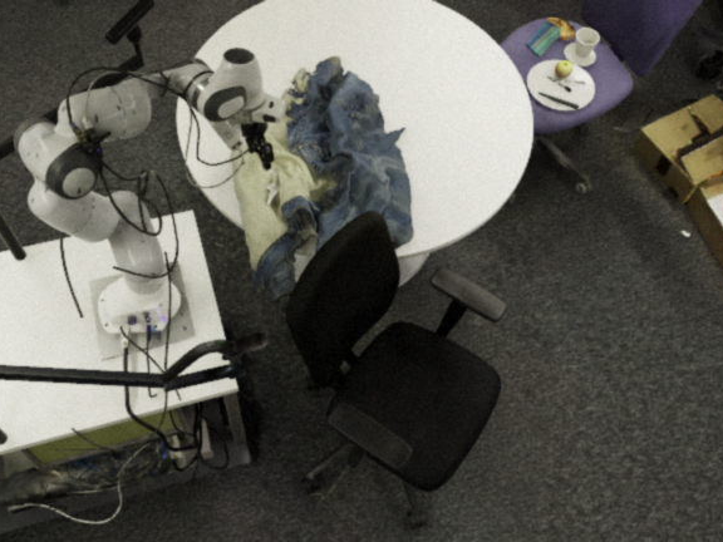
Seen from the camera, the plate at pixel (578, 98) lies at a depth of 2.96 m.
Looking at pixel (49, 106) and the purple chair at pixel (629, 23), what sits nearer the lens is the purple chair at pixel (629, 23).
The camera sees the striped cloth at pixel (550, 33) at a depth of 3.12 m.
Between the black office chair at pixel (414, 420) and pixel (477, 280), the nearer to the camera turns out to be the black office chair at pixel (414, 420).
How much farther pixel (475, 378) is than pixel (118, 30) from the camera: 0.48 m.
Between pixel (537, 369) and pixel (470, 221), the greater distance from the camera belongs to pixel (537, 369).
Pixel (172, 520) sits 2.65 m from the camera.
